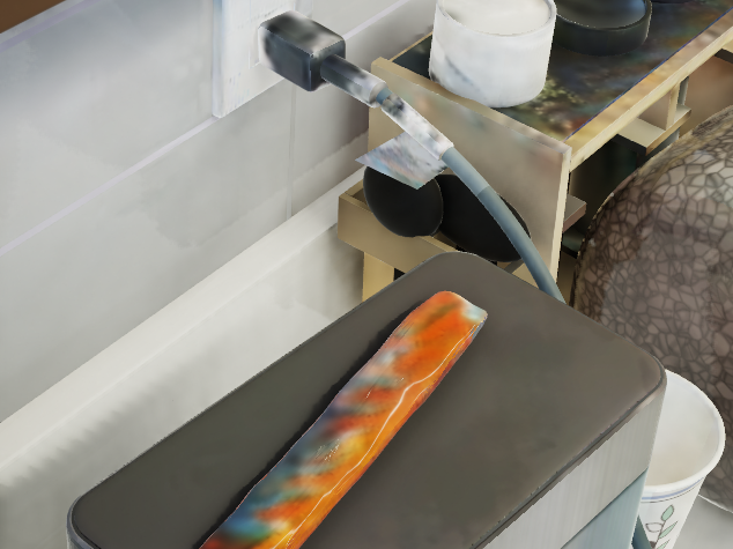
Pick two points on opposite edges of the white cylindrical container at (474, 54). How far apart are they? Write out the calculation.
Actual size ≈ 6.3 cm
Edges: (433, 30), (550, 50)
Size in the image = √((550 − 433)² + (50 − 30)²) = 119 px
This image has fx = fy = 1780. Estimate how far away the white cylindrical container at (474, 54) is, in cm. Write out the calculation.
Depth = focal length × actual size / size in the image = 1780 × 6.3 / 119 = 94.2 cm
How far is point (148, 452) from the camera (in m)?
0.700
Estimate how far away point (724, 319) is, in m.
0.925
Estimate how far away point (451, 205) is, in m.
0.950
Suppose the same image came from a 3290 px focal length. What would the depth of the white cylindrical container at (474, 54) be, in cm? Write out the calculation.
Depth = focal length × actual size / size in the image = 3290 × 6.3 / 119 = 174.2 cm
